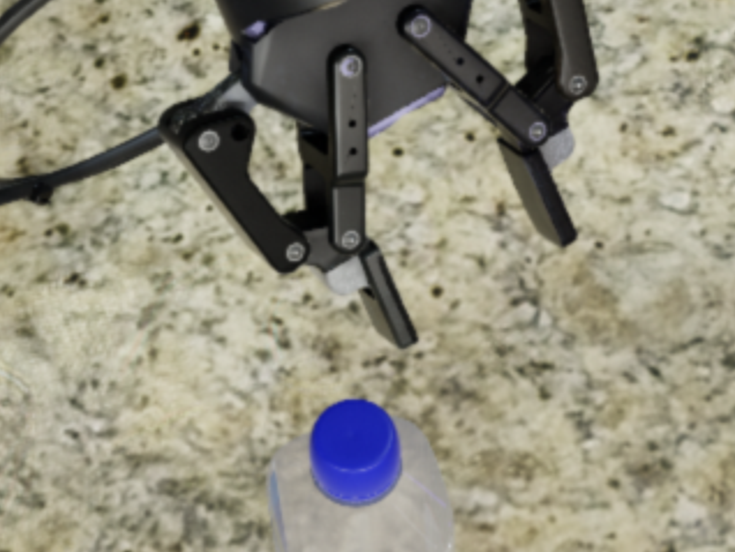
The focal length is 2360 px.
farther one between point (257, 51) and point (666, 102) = point (666, 102)
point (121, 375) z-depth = 101.1 centimeters
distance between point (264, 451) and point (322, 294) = 7.9 centimeters
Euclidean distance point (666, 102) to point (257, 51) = 39.7 centimeters
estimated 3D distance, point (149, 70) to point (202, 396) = 17.4 centimeters
